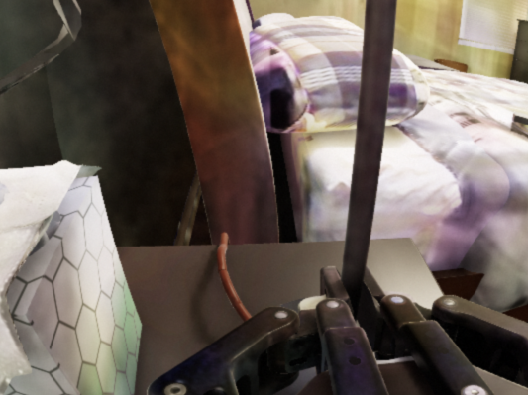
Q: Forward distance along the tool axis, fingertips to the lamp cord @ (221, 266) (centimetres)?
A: 9.9 cm
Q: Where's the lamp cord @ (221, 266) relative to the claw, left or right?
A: Left
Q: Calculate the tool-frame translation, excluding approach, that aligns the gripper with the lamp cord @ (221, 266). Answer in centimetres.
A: 7.4 cm to the left, 3.0 cm down
